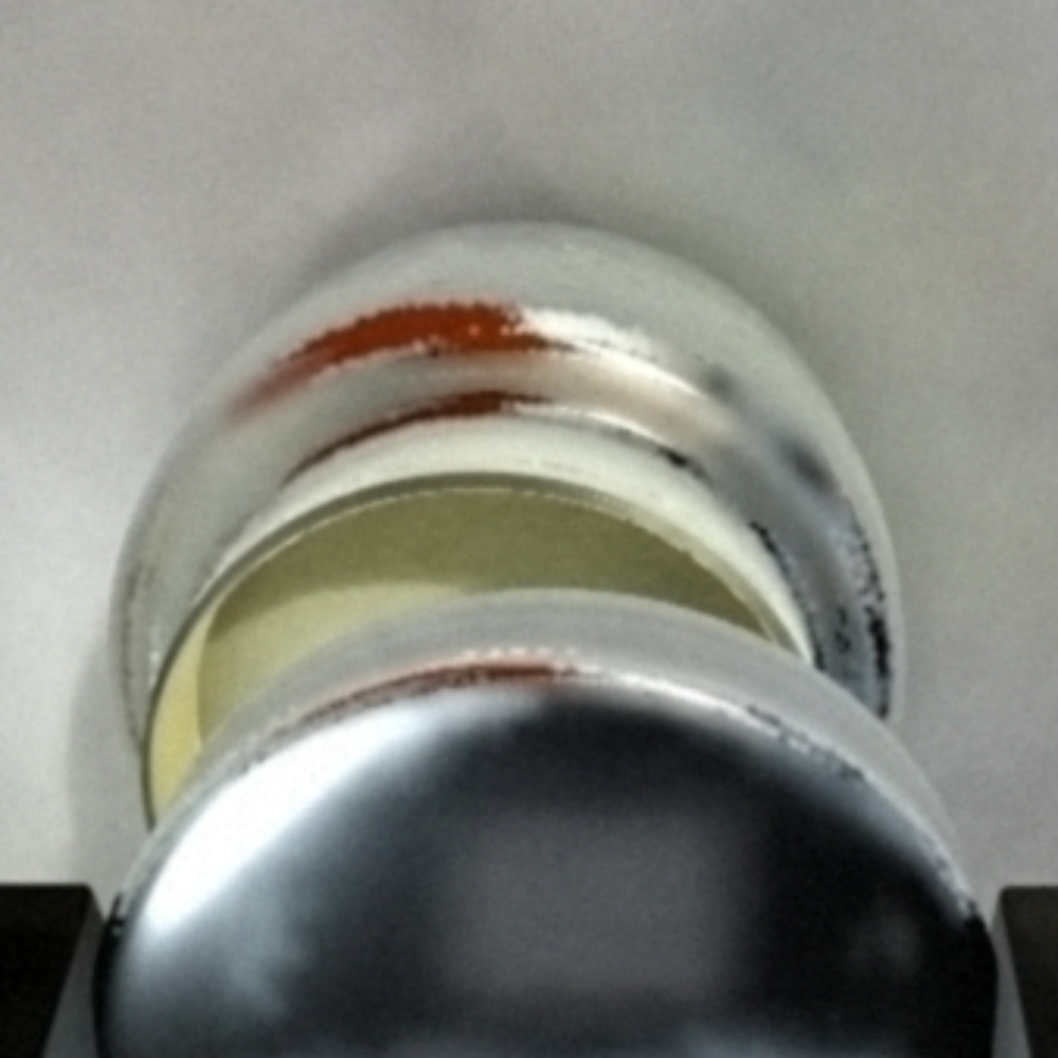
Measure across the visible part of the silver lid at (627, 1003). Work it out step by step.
Real size: about 6.0 cm
Edge pixels: (91, 1003), (998, 1003)
Apparent size = 998 - 91 = 907 px
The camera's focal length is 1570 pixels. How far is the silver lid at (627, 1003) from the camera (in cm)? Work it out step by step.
Depth = focal length * real size / apparent size = 1570 * 6.0 / 907 = 10.4 cm
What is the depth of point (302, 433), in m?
0.138
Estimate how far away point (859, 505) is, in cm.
14.6
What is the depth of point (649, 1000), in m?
0.103
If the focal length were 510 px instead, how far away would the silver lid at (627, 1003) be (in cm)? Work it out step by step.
Depth = focal length * real size / apparent size = 510 * 6.0 / 907 = 3.4 cm
